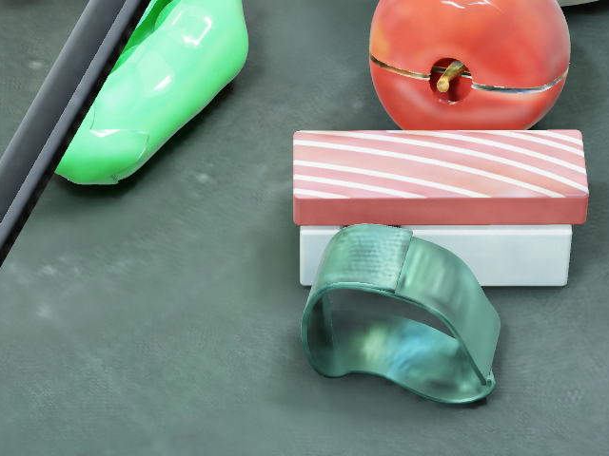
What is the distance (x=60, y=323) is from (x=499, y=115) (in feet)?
0.424

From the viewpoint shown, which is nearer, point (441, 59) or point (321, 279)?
point (321, 279)

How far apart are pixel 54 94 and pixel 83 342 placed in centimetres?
59.6

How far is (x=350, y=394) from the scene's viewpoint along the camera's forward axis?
0.662m

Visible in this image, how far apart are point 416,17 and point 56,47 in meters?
0.120

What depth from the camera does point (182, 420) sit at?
2.152 ft

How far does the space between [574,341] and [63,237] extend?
140mm

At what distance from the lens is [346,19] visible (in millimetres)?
766

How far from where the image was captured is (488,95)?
27.40 inches

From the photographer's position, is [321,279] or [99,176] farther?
[99,176]

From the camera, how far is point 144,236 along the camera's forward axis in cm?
70.2

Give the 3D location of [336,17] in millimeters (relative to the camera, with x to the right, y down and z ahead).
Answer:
(9, -62, 767)

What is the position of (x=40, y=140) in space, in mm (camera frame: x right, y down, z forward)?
(-8, -3, 82)

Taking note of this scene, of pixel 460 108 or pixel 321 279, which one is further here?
pixel 460 108

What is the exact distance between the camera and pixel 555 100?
70.9 cm

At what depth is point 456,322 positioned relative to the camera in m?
0.640

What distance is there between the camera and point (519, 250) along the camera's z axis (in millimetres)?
678
